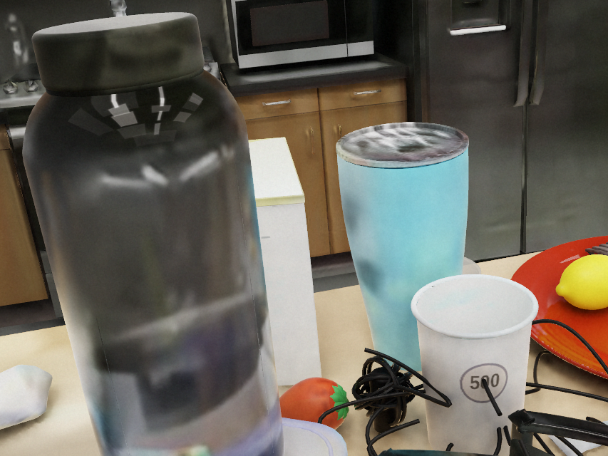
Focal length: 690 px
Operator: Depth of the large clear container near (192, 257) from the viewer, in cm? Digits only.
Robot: 27.8
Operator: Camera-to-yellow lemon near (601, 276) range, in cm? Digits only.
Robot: 56.3
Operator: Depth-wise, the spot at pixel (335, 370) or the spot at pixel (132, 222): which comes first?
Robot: spot at pixel (132, 222)
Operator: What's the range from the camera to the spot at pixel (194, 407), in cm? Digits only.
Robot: 30.0
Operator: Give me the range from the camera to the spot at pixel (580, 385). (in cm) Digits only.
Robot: 49.8
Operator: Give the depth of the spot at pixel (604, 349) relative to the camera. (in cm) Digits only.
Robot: 53.1
